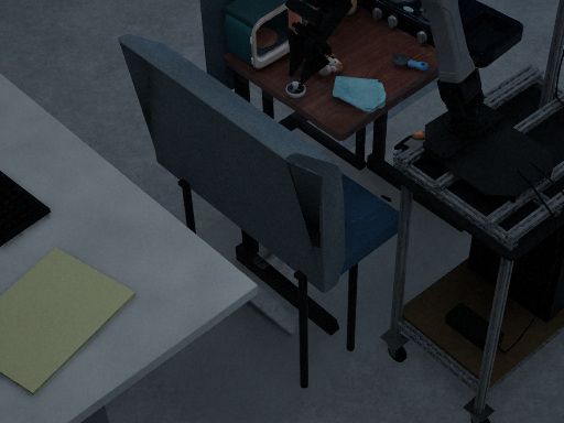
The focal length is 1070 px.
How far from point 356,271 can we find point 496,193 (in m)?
0.51

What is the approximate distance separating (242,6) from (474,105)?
1.903ft

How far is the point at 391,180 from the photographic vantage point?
326.9 cm

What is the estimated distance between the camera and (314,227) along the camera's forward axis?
7.501ft

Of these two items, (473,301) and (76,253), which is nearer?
(76,253)

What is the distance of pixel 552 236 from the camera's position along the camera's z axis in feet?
8.17

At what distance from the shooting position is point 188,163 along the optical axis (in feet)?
8.59

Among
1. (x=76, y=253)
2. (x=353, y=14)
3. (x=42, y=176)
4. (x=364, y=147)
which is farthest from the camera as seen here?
(x=364, y=147)

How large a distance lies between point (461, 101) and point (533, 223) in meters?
0.29

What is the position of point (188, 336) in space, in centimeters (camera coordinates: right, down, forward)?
(-17.4, 23.3, 200.3)

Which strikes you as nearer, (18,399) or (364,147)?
(18,399)

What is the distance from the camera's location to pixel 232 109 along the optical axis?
2247 millimetres

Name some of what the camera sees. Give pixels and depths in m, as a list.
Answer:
- light turquoise cloth (355, 88): 2.448 m

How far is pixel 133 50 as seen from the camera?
2395mm

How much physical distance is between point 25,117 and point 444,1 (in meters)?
0.98

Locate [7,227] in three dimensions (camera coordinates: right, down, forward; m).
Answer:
(-0.557, 0.032, 2.175)

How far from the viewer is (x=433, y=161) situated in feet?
7.81

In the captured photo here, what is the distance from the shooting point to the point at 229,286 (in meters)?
2.08
